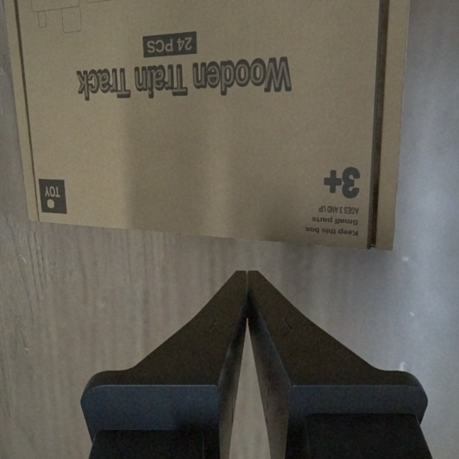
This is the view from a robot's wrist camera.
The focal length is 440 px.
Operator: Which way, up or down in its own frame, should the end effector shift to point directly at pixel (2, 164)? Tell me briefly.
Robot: Move the gripper down.
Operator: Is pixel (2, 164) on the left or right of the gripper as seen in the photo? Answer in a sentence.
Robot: The side of the gripper that pixel (2, 164) is on is the left.
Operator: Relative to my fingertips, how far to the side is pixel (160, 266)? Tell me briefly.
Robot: Measured left/right from the fingertips, pixel (160, 266) sits 5.9 cm left.
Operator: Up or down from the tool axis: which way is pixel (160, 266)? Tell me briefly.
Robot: Go down.
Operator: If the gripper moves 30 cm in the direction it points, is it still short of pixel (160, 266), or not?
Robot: No
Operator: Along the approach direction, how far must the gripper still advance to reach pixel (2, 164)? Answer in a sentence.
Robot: Moving straight along its axis, the tool tip reaches the level of pixel (2, 164) after 19.4 cm.
